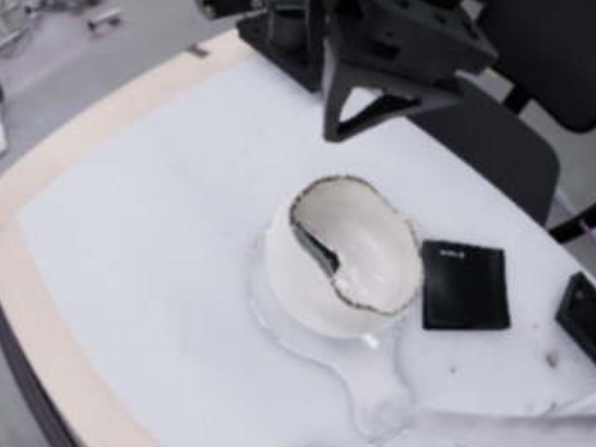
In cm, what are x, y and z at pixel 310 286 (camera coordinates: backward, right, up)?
(-21.9, 0.8, -4.2)

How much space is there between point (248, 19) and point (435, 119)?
517mm

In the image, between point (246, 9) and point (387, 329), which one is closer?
point (246, 9)

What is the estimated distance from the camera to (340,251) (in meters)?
0.33

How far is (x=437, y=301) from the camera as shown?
31.4cm

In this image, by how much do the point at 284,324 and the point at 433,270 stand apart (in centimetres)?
16.7

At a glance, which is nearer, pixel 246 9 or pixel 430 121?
pixel 246 9

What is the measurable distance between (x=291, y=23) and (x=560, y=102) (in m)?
0.84

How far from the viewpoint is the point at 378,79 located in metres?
0.12

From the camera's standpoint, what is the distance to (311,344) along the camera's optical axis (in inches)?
11.37

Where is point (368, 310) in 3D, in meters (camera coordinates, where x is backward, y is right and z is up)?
(-0.214, 0.046, -0.059)

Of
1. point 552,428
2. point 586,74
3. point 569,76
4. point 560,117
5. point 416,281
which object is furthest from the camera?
point 560,117

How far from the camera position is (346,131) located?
7.08 inches

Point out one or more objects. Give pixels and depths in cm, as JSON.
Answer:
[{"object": "white bowl", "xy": [323, 232], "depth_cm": 32.8}, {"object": "black leather wallet", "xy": [471, 287], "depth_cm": 32.2}, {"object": "white peg stand", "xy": [371, 385], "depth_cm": 27.5}]

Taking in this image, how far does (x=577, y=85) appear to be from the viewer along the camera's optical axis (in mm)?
612

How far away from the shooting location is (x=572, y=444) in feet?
0.21

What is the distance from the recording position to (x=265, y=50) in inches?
17.44

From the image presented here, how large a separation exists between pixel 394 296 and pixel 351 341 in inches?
2.28
